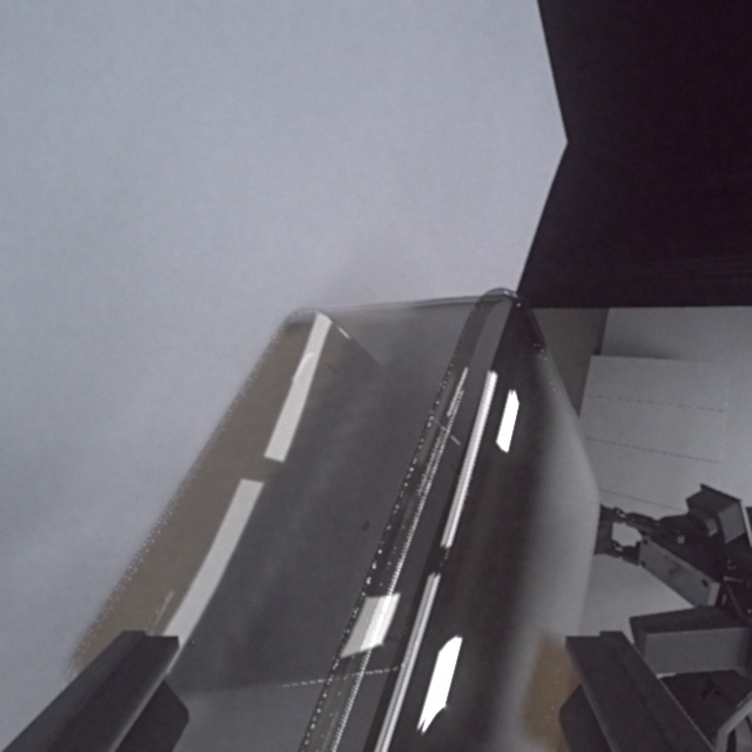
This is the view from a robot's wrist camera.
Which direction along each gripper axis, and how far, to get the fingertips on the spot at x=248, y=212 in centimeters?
left: 5.6, up: 11.5 and forward: 7.2
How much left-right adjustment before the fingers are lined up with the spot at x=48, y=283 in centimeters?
left: 9.3
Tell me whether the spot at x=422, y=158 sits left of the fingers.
no
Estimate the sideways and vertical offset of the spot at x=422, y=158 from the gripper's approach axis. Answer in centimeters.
right: 1.6 and up: 17.0
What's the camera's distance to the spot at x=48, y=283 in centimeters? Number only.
10.0
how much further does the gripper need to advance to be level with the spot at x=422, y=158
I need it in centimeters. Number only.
16.3
